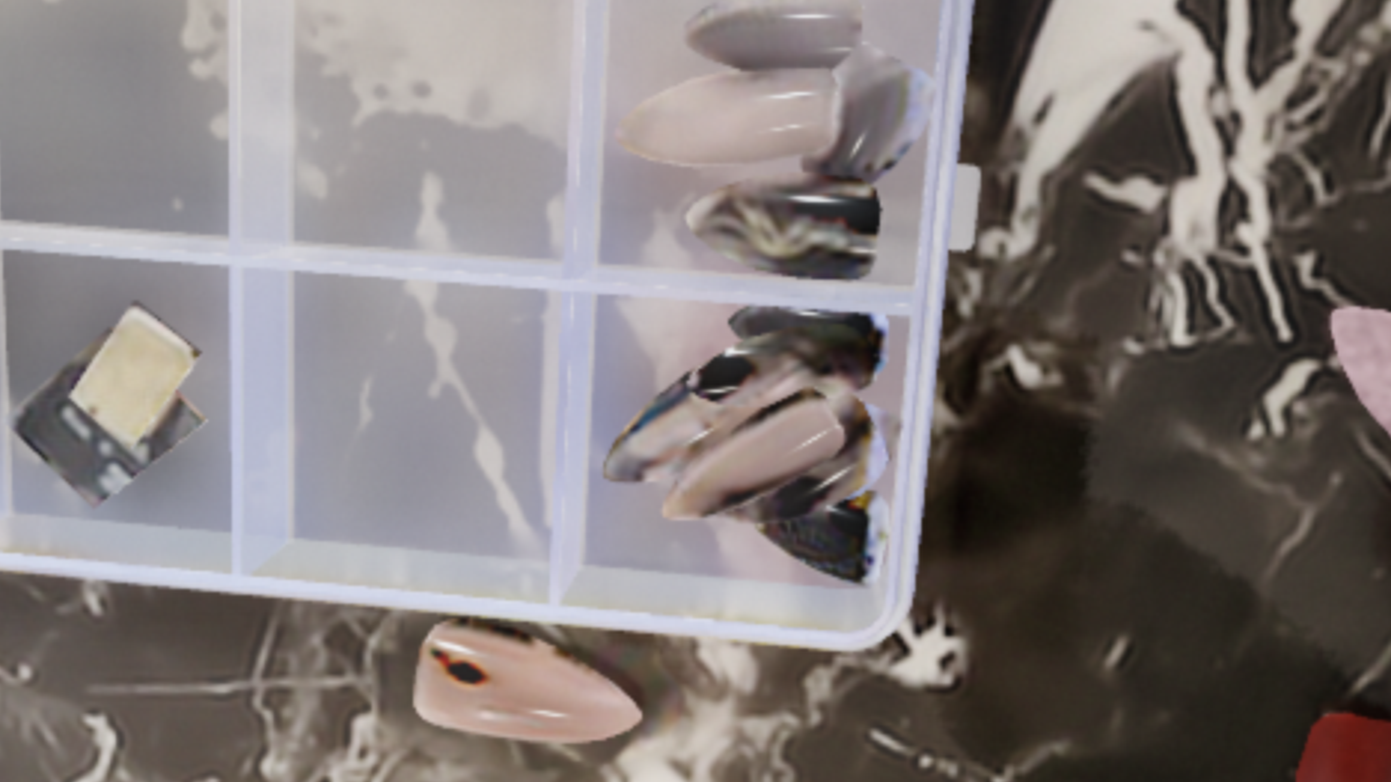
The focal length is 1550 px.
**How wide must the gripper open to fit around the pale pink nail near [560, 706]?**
Looks like 1.2 centimetres.

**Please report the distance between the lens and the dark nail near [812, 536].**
That's 16.2 centimetres.

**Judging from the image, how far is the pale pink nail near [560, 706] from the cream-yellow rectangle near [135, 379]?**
Estimated: 5.8 centimetres.

